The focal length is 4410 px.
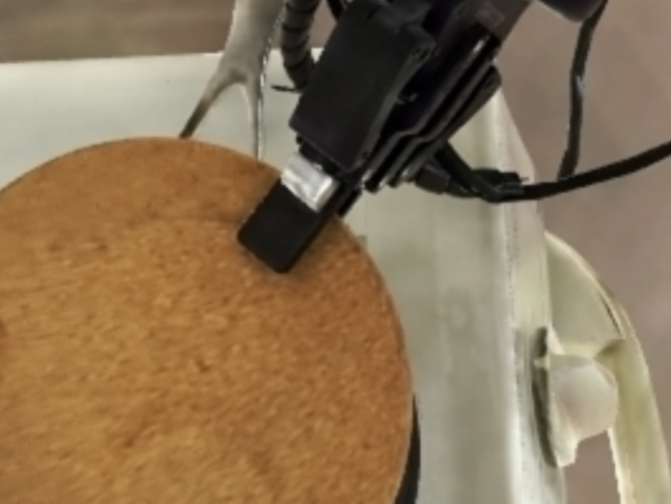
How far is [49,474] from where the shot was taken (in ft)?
4.92

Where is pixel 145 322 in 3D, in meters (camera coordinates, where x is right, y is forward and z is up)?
(-0.065, 1.498, -0.024)

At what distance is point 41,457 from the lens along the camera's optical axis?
1502 mm

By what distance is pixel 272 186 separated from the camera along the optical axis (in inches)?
58.71

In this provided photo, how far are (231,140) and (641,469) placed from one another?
8.71 inches

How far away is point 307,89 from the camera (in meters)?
1.45

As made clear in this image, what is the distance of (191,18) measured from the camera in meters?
2.67

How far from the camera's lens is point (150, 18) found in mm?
2671

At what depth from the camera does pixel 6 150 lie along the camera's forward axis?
1.64 meters

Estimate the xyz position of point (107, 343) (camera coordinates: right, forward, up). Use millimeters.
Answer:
(-78, 1500, -31)

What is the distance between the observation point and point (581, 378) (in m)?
1.66

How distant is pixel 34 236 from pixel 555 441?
250 mm

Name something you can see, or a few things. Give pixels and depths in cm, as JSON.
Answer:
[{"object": "round brown disc", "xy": [117, 403], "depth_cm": 149.7}]
